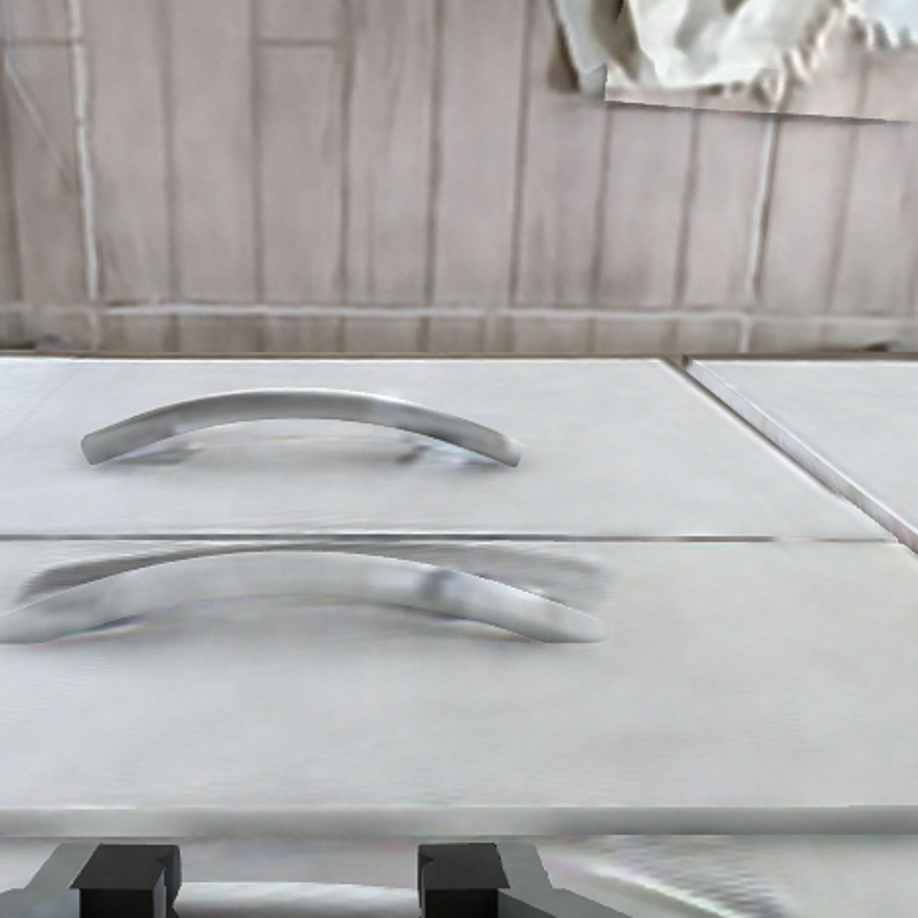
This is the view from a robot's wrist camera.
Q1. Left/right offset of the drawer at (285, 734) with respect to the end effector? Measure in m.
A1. Left by 0.010 meters

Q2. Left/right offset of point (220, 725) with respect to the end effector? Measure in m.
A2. Left by 0.025 meters

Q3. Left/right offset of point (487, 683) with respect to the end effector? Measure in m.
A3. Right by 0.037 meters

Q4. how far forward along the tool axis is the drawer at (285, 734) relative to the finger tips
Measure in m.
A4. 0.103 meters

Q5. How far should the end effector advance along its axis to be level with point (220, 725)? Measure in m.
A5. 0.106 meters

